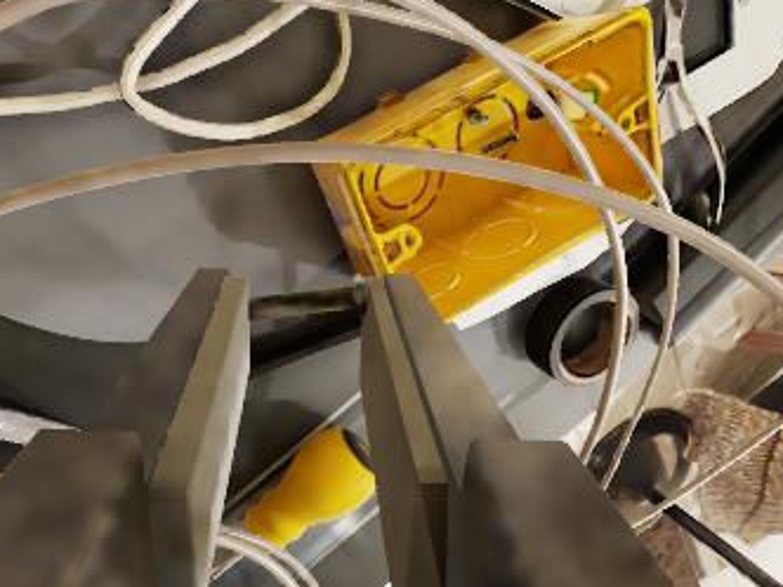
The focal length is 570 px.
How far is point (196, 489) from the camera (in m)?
0.042
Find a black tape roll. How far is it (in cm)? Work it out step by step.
Location: (576, 291)
Endpoints: (561, 384), (579, 276)
Size in pixels = √((579 - 561)² + (384 - 276)²) = 109 px
Physical size ≈ 5.0 cm
Depth = focal length × physical size / size in pixels = 570 × 5.0 / 109 = 26.1 cm
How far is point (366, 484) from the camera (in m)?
0.219
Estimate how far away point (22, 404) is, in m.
0.193
